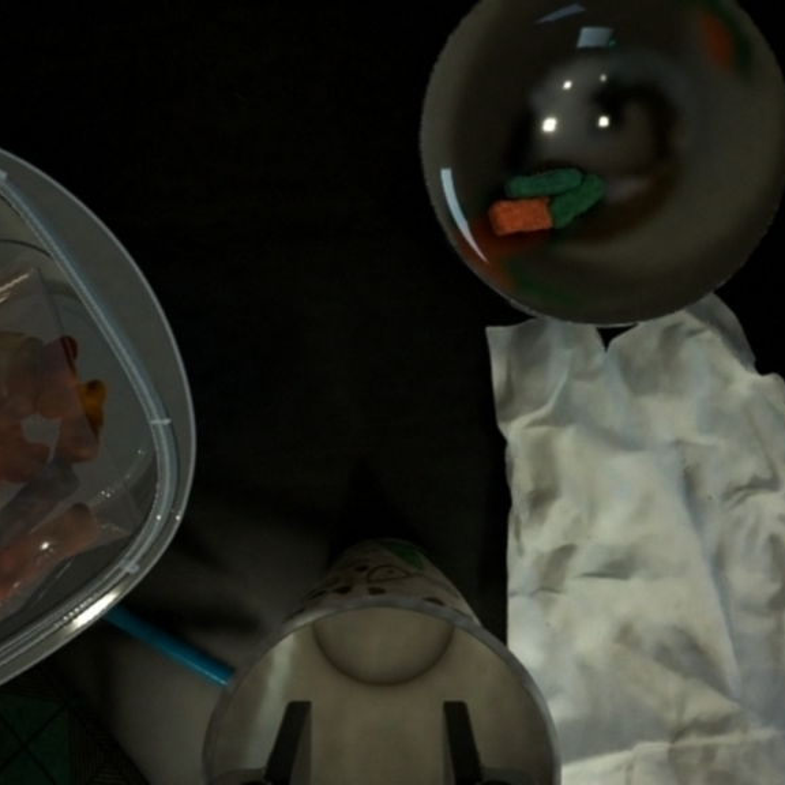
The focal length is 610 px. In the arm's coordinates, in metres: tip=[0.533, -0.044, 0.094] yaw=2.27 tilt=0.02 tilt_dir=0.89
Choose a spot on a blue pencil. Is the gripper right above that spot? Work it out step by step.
Blue pencil: at (217, 673)
Spot straight below the gripper: (381, 620)
Error right in the image: about -0.070 m
Error up in the image: about -0.025 m
Image right, in the arm's axes = (cos(yaw), sin(yaw)) = (cos(2.27), sin(2.27)) = (-0.644, 0.765)
Image up, in the arm's axes = (-sin(yaw), cos(yaw)) = (-0.765, -0.644)
Move = error right * image right + error up * image up = -0.070 * (-0.644, 0.765) + (-0.025) * (-0.765, -0.644) = (0.064, -0.037) m
New position = tip + move = (0.533, -0.044) + (0.064, -0.037) = (0.597, -0.081) m
Length of the move = sqrt(0.064^2 + (-0.037)^2) = 0.074 m
Lined up (within 0.02 m)? 0.074 >= 0.02, so no
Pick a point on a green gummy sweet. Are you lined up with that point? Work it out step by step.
Green gummy sweet: at (564, 205)
Spot straight below the gripper: (381, 620)
Error right in the image: about 0.075 m
Error up in the image: about 0.173 m
Image right, in the arm's axes = (cos(yaw), sin(yaw)) = (cos(2.27), sin(2.27)) = (-0.644, 0.765)
Image up, in the arm's axes = (-sin(yaw), cos(yaw)) = (-0.765, -0.644)
Move = error right * image right + error up * image up = 0.075 * (-0.644, 0.765) + 0.173 * (-0.765, -0.644) = (-0.181, -0.054) m
New position = tip + move = (0.533, -0.044) + (-0.181, -0.054) = (0.352, -0.098) m
Length of the move = sqrt((-0.181)^2 + (-0.054)^2) = 0.189 m
Lined up (within 0.02 m)? 0.189 >= 0.02, so no
